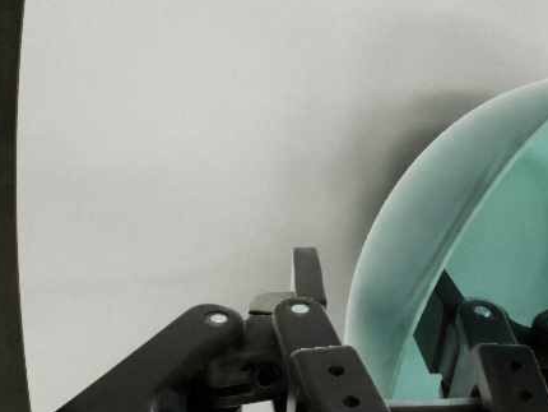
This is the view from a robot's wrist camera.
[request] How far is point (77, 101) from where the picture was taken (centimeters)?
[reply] Approx. 14.6 cm
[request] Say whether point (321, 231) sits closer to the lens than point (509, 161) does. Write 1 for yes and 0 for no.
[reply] 0
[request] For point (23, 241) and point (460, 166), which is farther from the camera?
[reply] Point (23, 241)
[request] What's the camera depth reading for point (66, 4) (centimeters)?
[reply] Approx. 13.7 cm
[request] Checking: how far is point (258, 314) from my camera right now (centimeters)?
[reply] Approx. 13.1 cm
